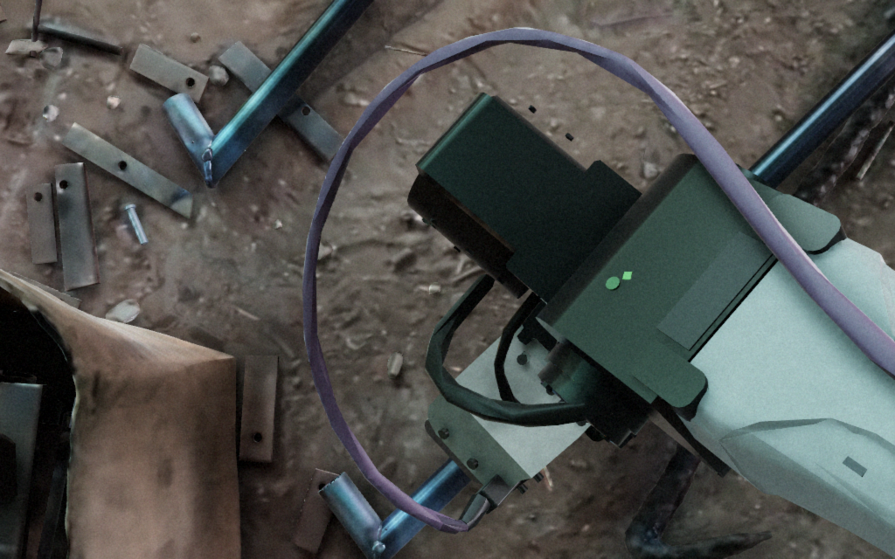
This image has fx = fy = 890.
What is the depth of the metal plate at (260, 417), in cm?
53.7
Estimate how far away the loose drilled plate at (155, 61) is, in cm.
56.7
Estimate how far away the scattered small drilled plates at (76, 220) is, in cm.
55.8
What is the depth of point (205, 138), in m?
0.54
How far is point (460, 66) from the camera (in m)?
0.55
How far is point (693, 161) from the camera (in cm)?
25.9
